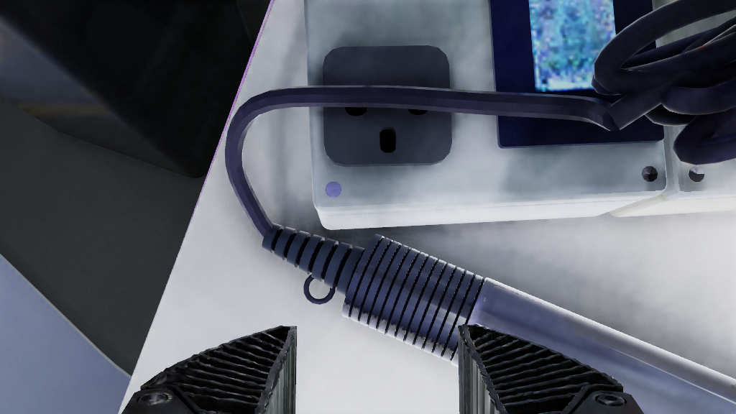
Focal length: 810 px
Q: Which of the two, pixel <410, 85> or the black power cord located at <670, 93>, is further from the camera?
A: Pixel <410, 85>
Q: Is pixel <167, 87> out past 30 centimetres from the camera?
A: Yes
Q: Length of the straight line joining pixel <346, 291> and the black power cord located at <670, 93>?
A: 14.2 centimetres
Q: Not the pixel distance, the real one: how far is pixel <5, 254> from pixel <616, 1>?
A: 67.4 centimetres
